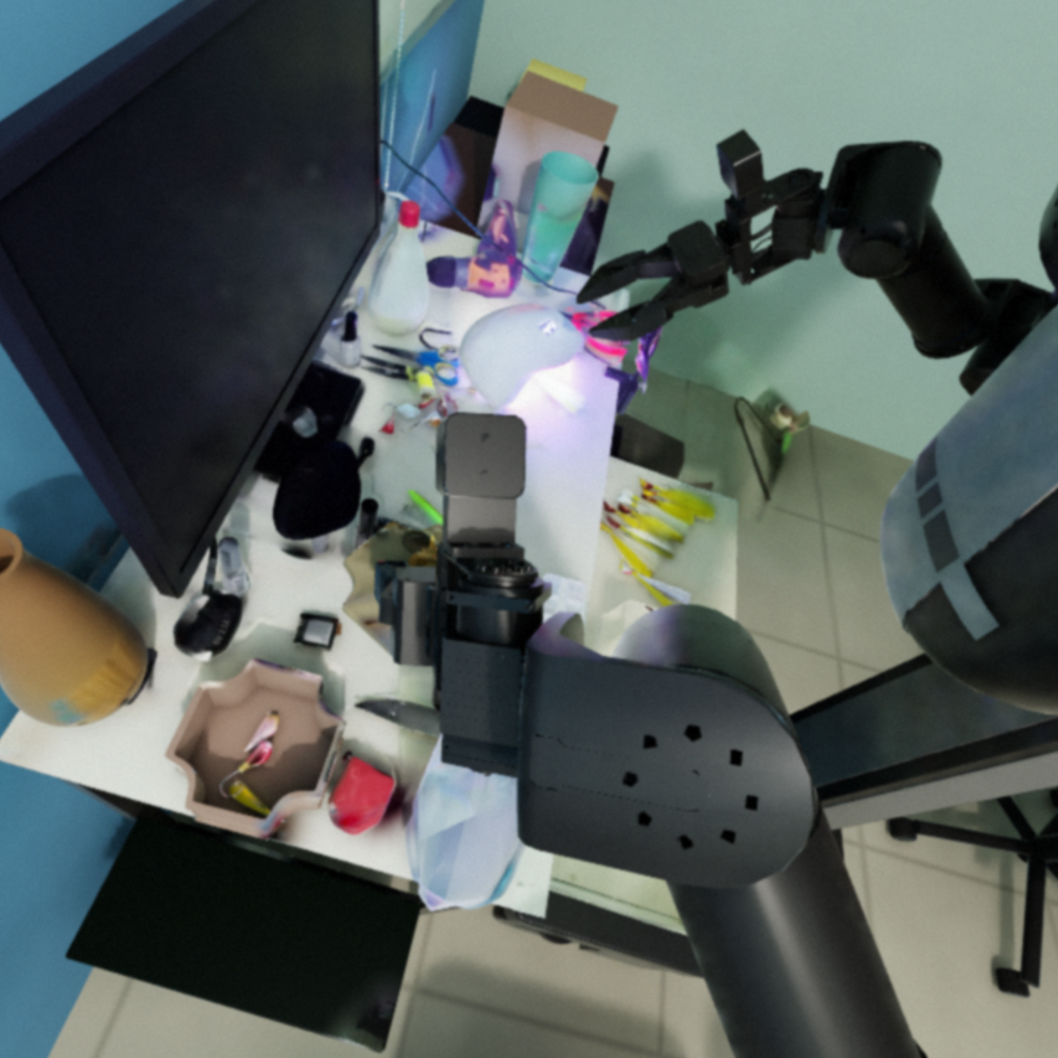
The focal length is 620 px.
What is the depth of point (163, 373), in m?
0.449
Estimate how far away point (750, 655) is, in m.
0.254
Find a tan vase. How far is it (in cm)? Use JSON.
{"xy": [44, 672], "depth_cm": 46.6}
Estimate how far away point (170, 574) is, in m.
0.525
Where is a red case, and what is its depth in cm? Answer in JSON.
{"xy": [357, 782], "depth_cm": 56.0}
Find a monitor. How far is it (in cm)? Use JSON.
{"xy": [173, 195], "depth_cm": 41.2}
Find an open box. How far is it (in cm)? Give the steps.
Position in the image: (217, 753)
Opposite edges: (180, 722), (331, 772)
Size in pixels = √((331 − 180)² + (772 − 722)²) = 159 px
Real size ≈ 13.4 cm
Distance = focal length × real size ÷ size in pixels = 620 × 13.4 ÷ 159 = 52.3 cm
